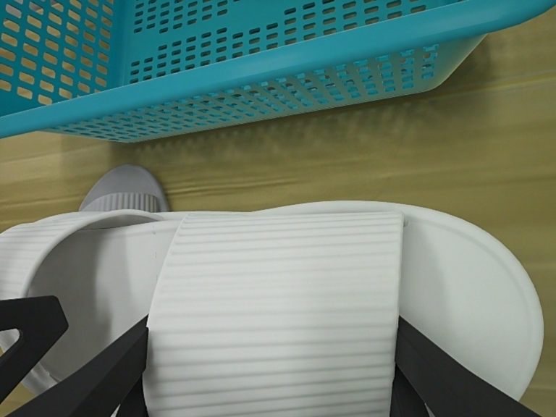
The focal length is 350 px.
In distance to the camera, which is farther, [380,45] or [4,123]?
[4,123]

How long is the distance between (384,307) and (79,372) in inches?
2.74

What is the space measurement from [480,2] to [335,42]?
5.0 centimetres

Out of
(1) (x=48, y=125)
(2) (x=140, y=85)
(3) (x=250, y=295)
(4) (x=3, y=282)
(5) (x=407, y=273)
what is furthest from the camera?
(1) (x=48, y=125)

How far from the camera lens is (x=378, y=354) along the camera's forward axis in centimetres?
9.1

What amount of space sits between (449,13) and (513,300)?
9.9 centimetres

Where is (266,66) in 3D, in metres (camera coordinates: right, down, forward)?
(-0.005, -0.060, 0.149)

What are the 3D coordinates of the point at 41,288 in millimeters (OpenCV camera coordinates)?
(-122, 41, 182)

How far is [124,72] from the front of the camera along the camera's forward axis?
324 mm

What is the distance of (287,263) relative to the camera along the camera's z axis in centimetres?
9.5

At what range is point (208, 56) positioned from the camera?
0.955ft

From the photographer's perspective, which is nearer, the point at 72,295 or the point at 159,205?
the point at 72,295

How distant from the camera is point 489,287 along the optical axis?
0.112 metres

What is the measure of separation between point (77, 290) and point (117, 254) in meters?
0.032

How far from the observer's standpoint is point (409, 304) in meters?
0.120

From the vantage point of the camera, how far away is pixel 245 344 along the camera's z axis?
0.294 feet

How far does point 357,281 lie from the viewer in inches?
3.59
